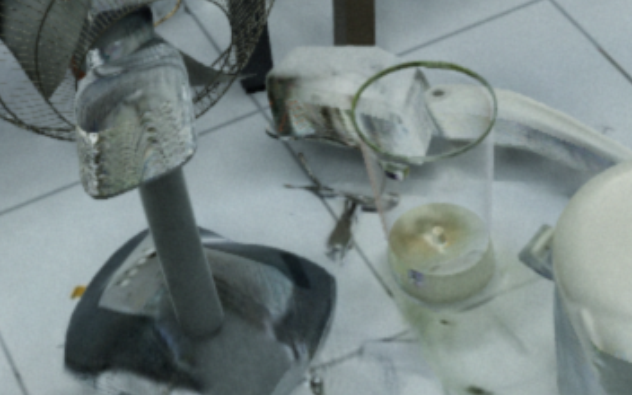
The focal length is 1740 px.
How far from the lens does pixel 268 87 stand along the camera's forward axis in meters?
2.005

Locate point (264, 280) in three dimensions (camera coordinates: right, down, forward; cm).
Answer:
(-5.5, 9.0, 187.9)

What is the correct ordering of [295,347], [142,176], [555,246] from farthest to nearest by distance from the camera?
1. [295,347]
2. [555,246]
3. [142,176]

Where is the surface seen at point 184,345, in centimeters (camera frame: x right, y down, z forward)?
(-13.8, 15.5, 181.9)

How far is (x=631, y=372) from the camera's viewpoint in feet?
5.163

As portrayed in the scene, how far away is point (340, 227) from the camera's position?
198.9 cm

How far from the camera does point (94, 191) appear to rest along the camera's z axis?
154.9 centimetres

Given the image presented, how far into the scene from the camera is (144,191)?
5.466 feet

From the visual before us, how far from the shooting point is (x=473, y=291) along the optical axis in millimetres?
1904

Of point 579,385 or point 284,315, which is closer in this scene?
point 579,385

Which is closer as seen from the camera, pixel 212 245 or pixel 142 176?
pixel 142 176

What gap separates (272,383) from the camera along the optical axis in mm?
1813

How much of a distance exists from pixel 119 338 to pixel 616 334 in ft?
1.808

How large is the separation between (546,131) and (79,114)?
61.0cm

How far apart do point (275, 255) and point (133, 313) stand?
175mm

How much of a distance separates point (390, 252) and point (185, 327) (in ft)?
0.820

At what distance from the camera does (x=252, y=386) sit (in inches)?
70.98

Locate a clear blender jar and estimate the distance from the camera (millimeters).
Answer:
(417, 185), 1768 millimeters
